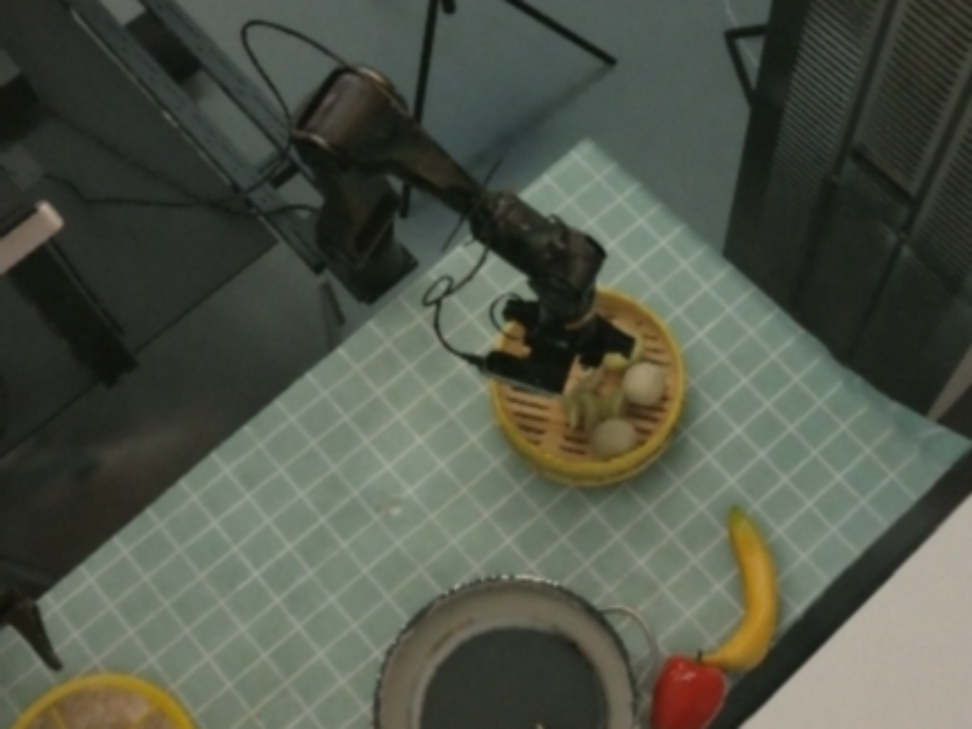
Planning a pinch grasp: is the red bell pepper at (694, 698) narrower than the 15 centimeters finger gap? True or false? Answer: True.
